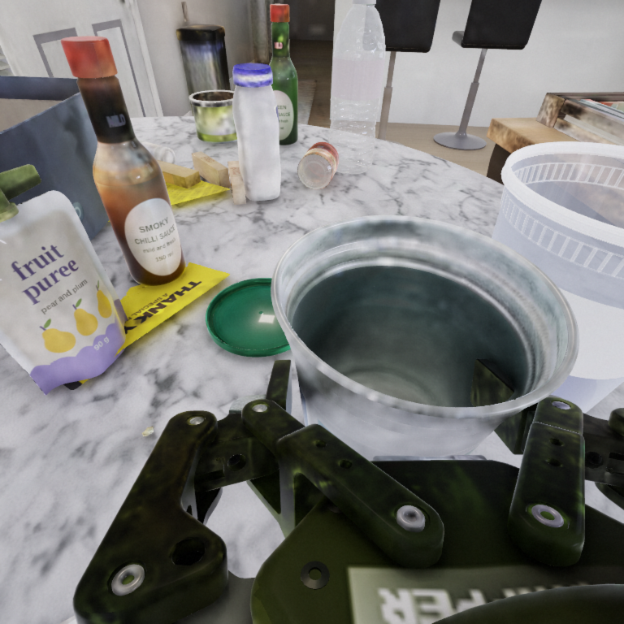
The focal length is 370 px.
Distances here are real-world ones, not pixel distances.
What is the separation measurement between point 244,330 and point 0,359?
17.5 cm

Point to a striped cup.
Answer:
[398,336]

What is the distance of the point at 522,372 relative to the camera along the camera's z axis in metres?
0.129

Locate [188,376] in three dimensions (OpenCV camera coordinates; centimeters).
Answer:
(-8.6, 4.5, 25.7)

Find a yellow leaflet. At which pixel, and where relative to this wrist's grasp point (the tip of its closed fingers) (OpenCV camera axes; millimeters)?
[165, 302], offset (-152, -35, 136)

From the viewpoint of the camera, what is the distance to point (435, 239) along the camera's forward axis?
0.159 m

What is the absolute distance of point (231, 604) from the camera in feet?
0.217

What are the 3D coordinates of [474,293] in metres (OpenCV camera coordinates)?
(0.069, -0.008, 0.156)

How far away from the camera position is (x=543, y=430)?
0.095 metres

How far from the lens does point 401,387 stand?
0.701 feet

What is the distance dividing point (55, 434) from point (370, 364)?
0.194m

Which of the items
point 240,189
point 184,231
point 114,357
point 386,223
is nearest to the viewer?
point 386,223

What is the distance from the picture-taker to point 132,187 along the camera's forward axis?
26.6 cm

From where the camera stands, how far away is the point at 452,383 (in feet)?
0.597

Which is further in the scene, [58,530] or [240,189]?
[240,189]

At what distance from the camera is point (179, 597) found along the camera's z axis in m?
0.062

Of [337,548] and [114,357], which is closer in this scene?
[337,548]

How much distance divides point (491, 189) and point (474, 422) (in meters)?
0.484

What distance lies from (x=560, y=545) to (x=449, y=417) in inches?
1.17

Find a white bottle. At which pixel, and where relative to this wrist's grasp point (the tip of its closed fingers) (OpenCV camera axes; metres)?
(256, 145), offset (-0.090, -0.207, 0.228)

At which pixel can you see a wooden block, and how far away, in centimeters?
(220, 171), 46.1 centimeters

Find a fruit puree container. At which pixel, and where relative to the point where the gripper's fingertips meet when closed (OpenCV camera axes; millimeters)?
(45, 333), offset (-188, -14, 47)
